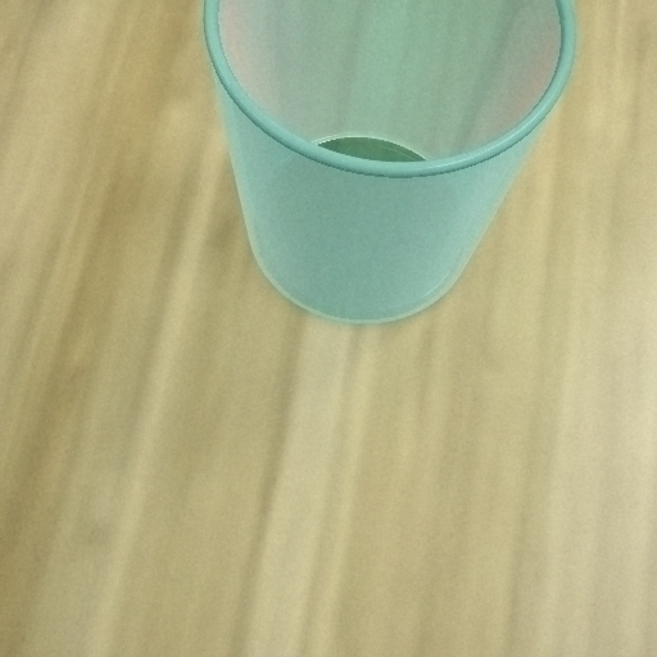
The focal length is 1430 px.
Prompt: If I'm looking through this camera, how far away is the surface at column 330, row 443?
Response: 0.335 m

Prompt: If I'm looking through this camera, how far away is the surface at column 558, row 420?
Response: 0.341 m

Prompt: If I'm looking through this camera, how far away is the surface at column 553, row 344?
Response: 0.350 m

